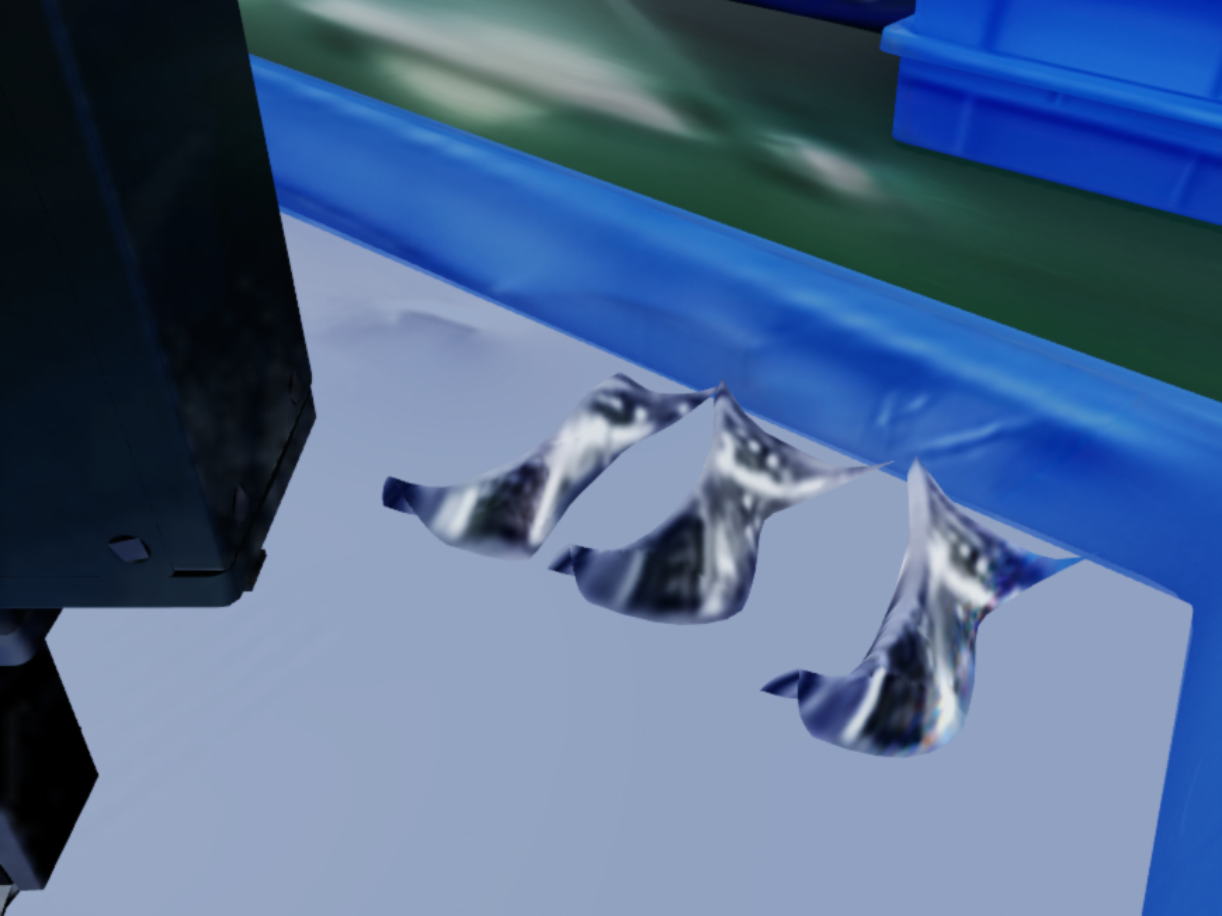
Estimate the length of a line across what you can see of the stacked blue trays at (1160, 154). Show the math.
Actual span ≈ 7.0 cm
Endpoints: (1147, 206), (1175, 97)
Apparent span = √((1175 - 1147)² + (206 - 97)²) = 113 px
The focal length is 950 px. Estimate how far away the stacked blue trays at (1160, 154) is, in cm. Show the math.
Distance = focal length × actual span / apparent span = 950 × 7.0 / 113 = 58.8 cm
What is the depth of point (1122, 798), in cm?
23.8
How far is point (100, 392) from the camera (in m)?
0.100
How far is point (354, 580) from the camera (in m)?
0.272
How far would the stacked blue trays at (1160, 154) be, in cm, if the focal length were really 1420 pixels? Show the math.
Distance = focal length × actual span / apparent span = 1420 × 7.0 / 113 = 88.0 cm
